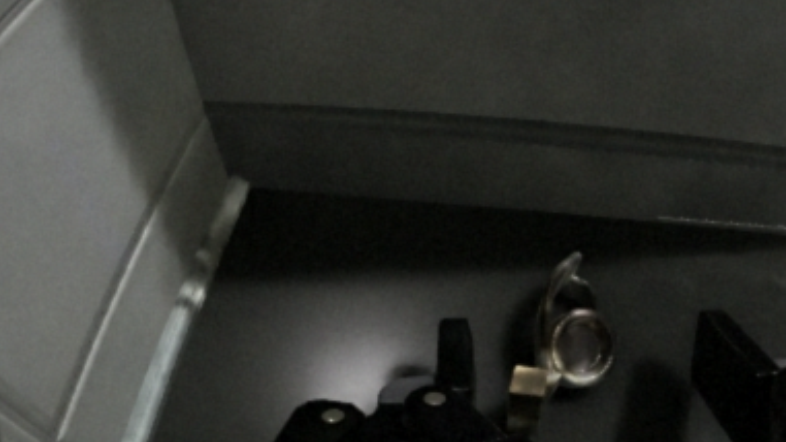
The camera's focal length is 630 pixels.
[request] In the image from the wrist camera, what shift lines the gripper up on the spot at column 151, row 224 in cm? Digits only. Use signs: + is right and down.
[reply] (-11.9, -3.0)
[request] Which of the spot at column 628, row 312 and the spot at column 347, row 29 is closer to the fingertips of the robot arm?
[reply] spot at column 628, row 312
